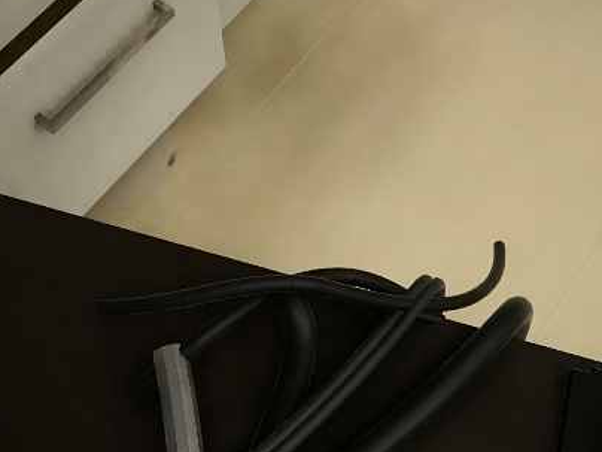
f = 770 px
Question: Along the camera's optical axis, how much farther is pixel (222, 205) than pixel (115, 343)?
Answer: 1.0 m

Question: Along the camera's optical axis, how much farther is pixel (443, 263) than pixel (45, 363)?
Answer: 1.0 m

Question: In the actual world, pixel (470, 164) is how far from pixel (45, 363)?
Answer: 1.1 m

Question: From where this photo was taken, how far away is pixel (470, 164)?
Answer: 1.3 m

